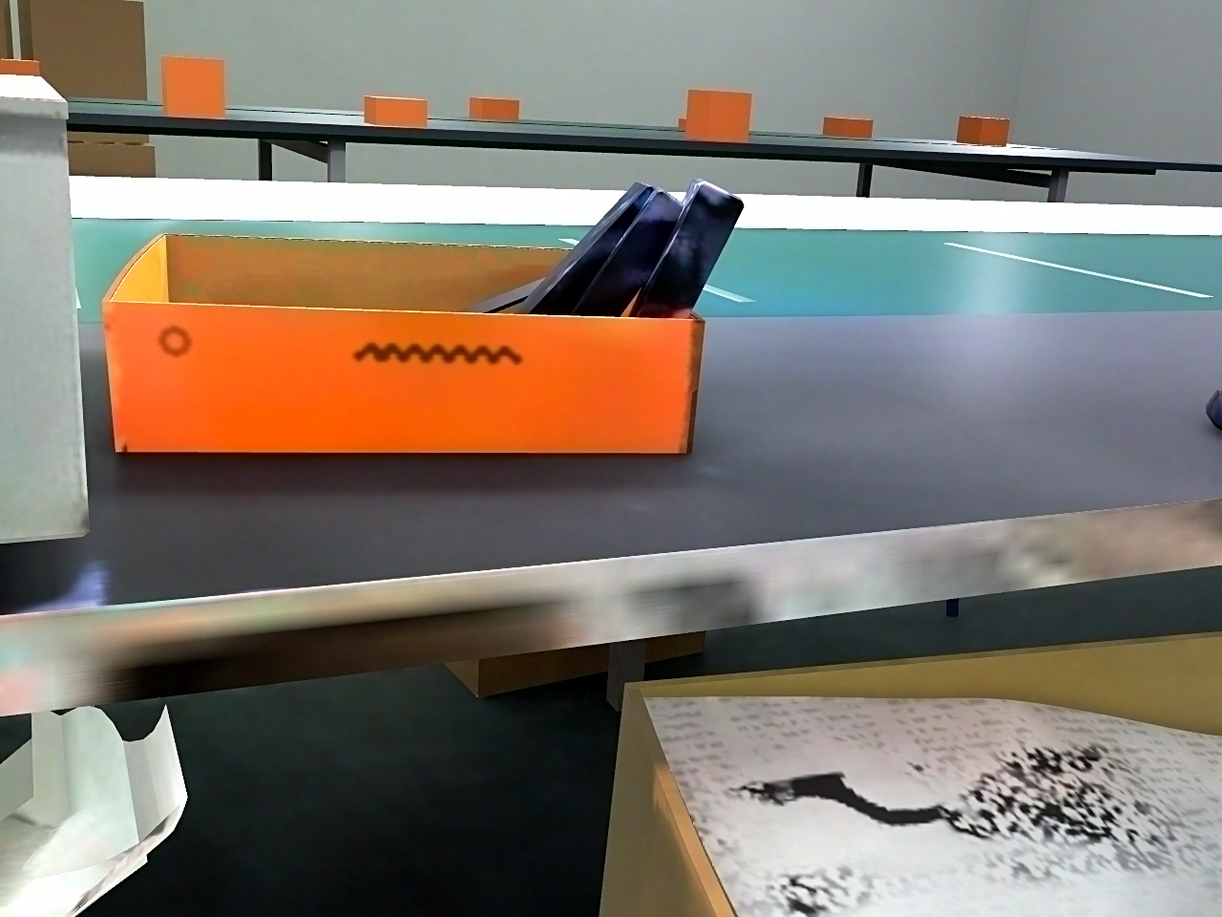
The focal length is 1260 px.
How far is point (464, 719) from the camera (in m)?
1.818
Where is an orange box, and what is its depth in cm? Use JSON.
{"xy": [241, 301], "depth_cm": 60.8}
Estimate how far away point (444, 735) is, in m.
1.770
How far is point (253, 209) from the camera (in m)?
1.221
